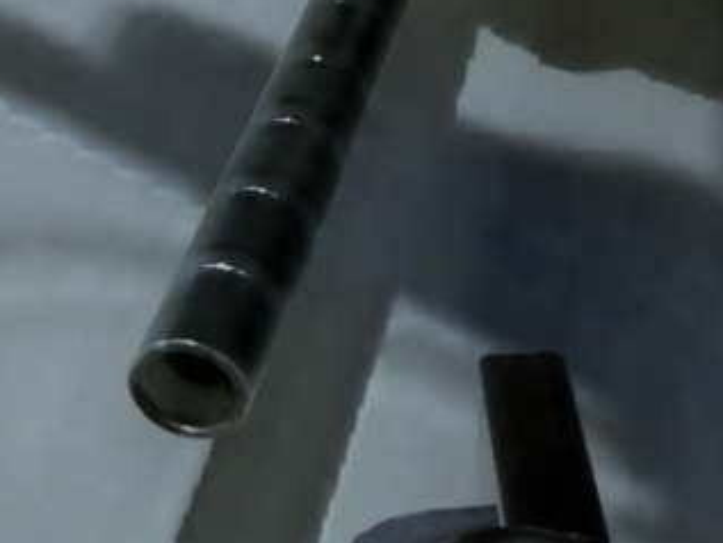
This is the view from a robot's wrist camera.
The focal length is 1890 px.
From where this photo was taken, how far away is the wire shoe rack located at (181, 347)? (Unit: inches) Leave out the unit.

12.8

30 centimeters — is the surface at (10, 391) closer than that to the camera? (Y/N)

N

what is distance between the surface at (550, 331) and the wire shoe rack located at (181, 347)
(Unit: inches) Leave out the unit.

5.8

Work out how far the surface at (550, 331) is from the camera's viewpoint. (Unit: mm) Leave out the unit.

452

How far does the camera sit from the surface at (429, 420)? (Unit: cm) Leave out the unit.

41.2

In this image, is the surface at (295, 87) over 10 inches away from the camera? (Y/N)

Y

